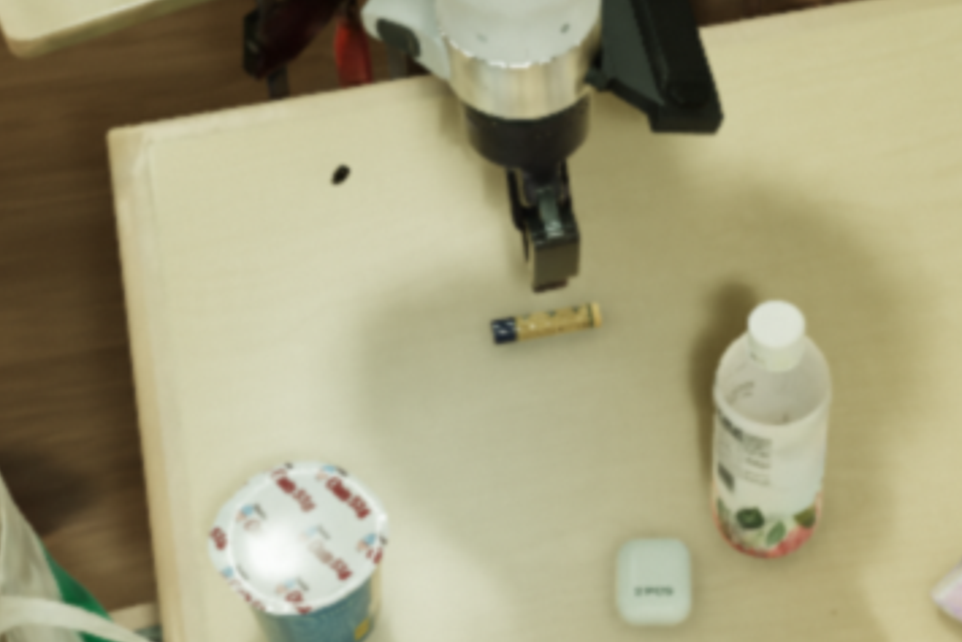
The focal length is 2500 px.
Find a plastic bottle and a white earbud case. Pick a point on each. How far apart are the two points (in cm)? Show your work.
Plastic bottle: pixel (773, 518), depth ≈ 144.7 cm
White earbud case: pixel (646, 572), depth ≈ 145.9 cm
Offset in the image plane ≈ 8.1 cm
Depth offset = 145.9 - 144.7 = 1.2 cm
Total distance = √(offset in the image plane² + depth offset²) = √(8.1² + 1.2²) = 8.2 cm
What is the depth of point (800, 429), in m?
1.37
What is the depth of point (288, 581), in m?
1.39
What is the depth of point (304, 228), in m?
1.63
